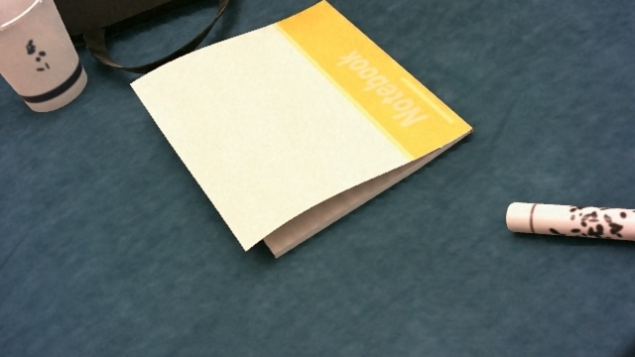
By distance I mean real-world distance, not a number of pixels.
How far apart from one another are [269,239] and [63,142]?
236 millimetres

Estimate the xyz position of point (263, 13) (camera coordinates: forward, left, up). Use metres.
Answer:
(0.875, 0.042, 0.130)

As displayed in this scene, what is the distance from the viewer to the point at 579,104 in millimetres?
682

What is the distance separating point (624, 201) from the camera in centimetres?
61.6

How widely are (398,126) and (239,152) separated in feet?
0.341

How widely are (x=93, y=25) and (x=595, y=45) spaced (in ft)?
1.347

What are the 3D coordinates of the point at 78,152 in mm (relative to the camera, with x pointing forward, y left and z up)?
(824, 176, 19)

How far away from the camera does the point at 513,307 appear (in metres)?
0.589

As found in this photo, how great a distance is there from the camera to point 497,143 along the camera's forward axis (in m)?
0.682

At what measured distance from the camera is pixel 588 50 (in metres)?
0.715

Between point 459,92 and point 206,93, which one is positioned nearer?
point 459,92

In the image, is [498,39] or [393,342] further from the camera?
[498,39]

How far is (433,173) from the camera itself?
683 mm

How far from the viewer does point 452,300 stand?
0.606 metres

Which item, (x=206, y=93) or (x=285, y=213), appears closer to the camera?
(x=285, y=213)

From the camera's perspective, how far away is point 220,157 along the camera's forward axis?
2.381 feet

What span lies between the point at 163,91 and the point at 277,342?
246mm
